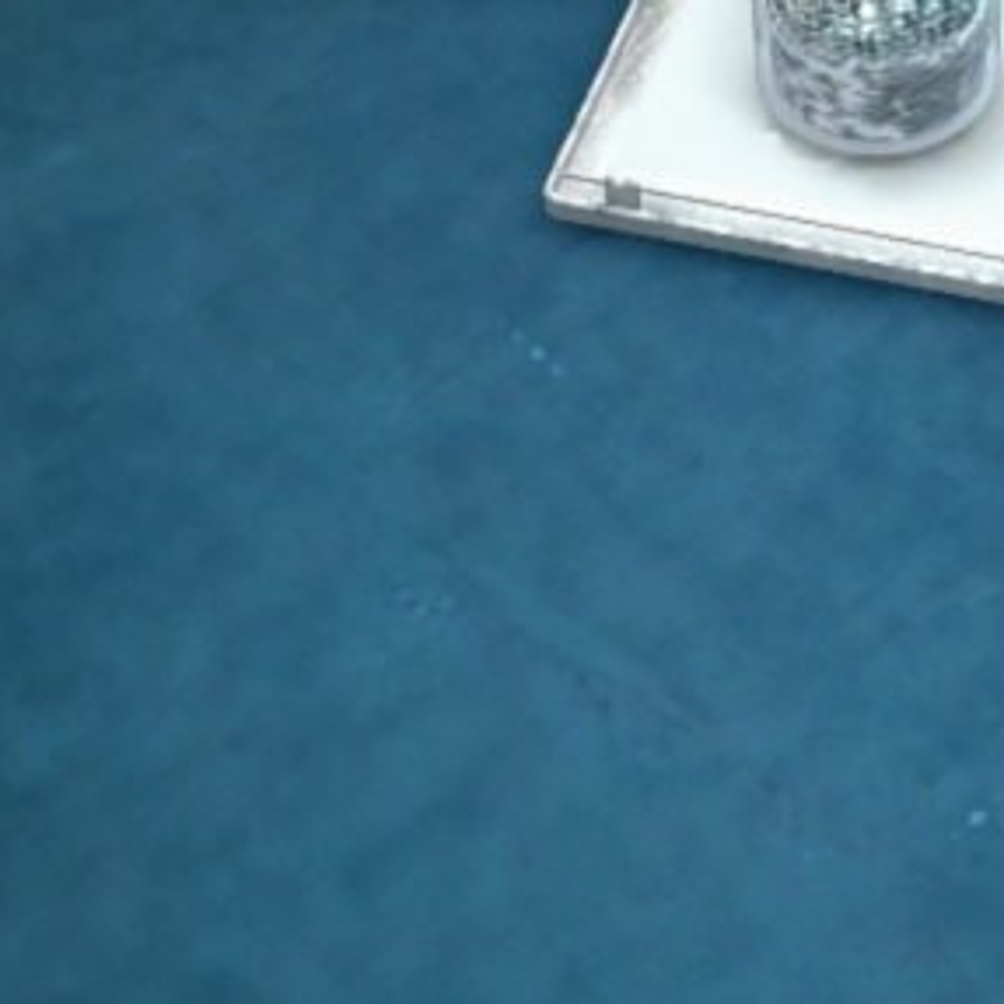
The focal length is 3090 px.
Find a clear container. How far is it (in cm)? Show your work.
Position in the image: (799, 89)
Edges: (755, 76), (997, 76)
Span in pixels = 997 − 755 = 242 px
Physical span ≈ 5.6 cm
Depth = focal length × physical span ÷ span in pixels = 3090 × 5.6 ÷ 242 = 71.5 cm
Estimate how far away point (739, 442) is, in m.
0.671
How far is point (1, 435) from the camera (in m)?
0.673
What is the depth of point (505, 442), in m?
0.672
